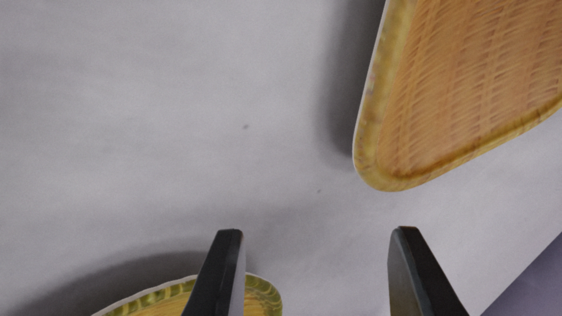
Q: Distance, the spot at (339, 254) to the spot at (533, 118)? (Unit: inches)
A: 6 inches.
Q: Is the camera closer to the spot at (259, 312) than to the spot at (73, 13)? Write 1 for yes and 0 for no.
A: 0
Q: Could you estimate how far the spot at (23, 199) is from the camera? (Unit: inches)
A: 8 inches.
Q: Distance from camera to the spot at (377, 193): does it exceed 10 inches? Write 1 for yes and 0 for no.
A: 1
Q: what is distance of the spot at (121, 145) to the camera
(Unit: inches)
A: 8 inches.
